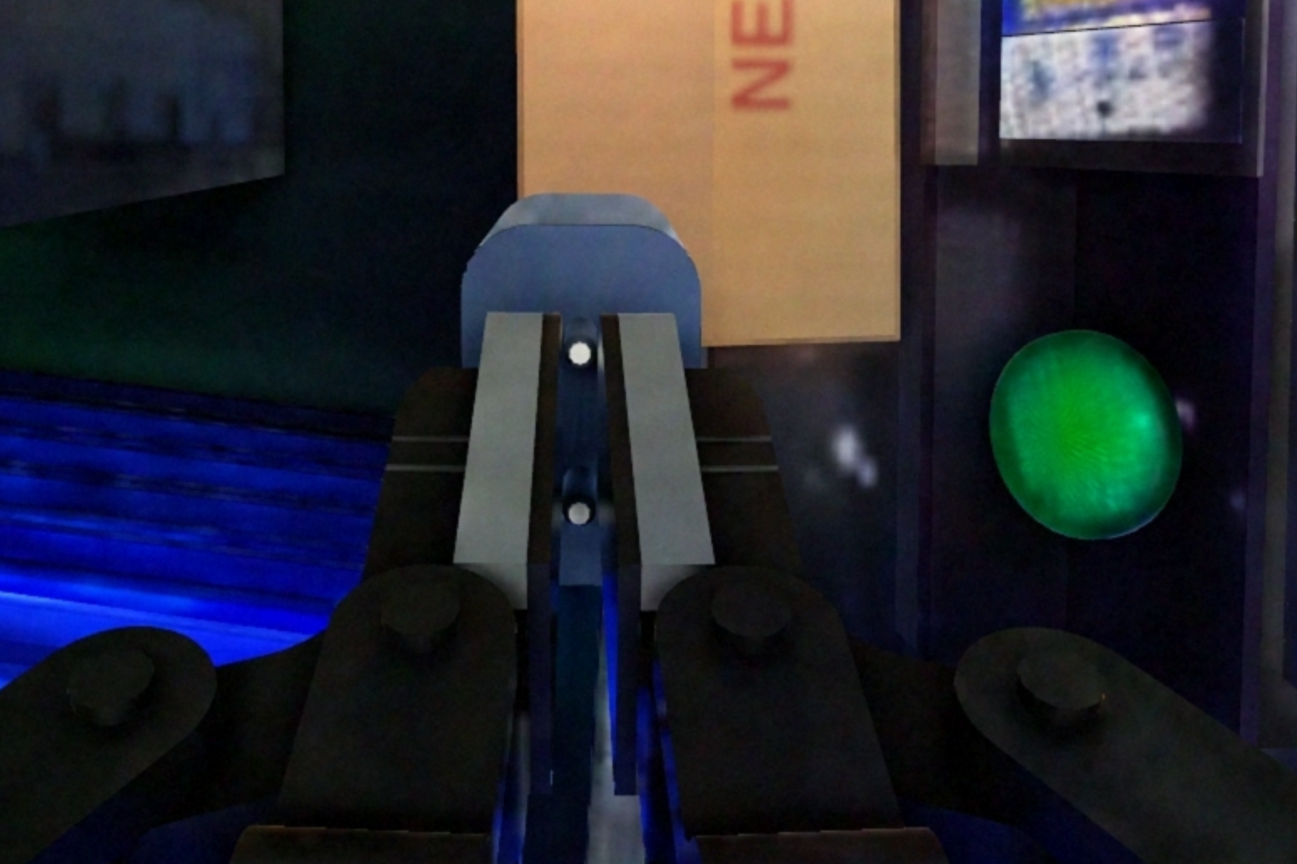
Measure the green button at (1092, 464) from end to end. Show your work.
True size: about 3.8 cm
Edge pixels: (1063, 331), (1108, 537)
Size in the image = sqrt((1108 - 1063)^2 + (537 - 331)^2) = 211 px
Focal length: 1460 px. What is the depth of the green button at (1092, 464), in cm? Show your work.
Depth = focal length * true size / size in the image = 1460 * 3.8 / 211 = 26.3 cm
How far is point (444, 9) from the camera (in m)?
1.021
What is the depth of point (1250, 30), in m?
0.234
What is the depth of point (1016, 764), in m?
0.083
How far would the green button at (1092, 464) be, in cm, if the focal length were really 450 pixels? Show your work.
Depth = focal length * true size / size in the image = 450 * 3.8 / 211 = 8.1 cm
